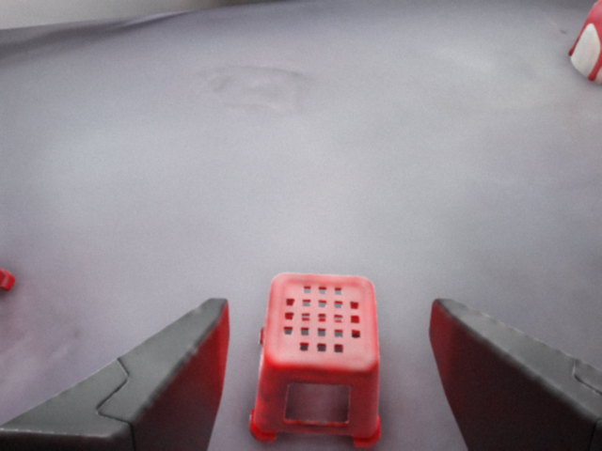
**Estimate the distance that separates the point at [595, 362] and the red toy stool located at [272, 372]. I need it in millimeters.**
114 millimeters

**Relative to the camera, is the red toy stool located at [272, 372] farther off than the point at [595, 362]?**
no

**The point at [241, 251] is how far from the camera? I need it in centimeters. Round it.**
19 centimeters

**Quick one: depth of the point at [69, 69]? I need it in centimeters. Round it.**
28 centimeters

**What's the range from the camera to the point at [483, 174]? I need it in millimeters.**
220 millimeters

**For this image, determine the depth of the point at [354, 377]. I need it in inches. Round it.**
4 inches

